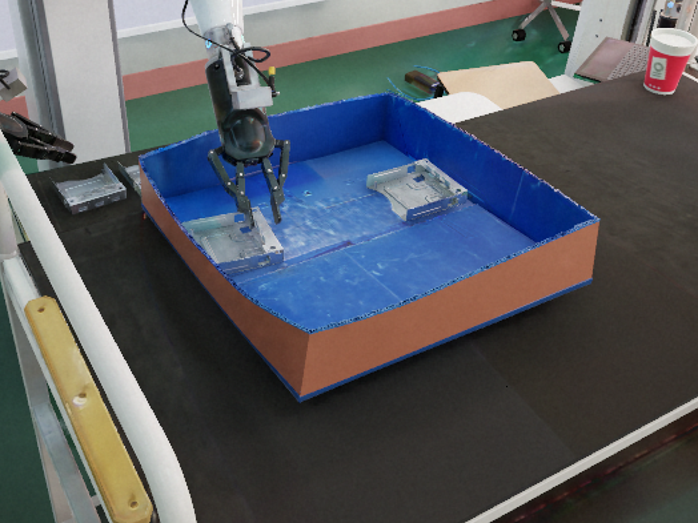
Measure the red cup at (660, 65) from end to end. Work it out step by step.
Actual size: about 12.9 cm
Edge pixels: (649, 90), (678, 29)
Apparent size = sqrt((678 - 649)^2 + (90 - 29)^2) = 68 px
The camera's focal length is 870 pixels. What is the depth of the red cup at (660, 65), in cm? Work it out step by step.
Distance from the camera = focal length * actual size / apparent size = 870 * 12.9 / 68 = 165.0 cm
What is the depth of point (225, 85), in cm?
122.1
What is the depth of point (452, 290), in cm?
100.0
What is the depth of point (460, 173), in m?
1.352
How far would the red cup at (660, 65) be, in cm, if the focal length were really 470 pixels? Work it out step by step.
Distance from the camera = focal length * actual size / apparent size = 470 * 12.9 / 68 = 89.2 cm
